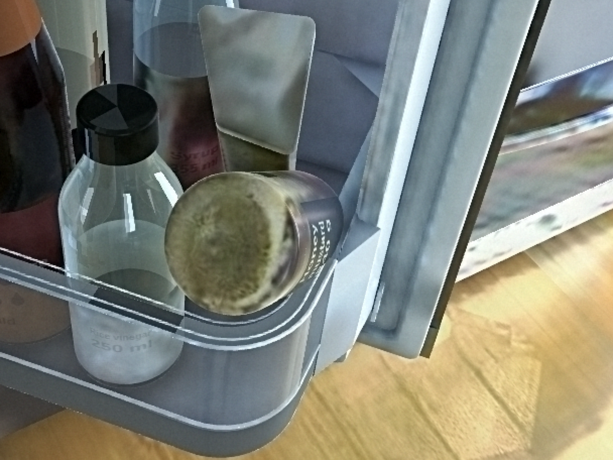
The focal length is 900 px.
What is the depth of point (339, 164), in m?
0.562
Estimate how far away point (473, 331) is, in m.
1.649
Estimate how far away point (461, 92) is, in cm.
41.1
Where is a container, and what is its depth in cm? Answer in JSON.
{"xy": [267, 74], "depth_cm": 40.9}
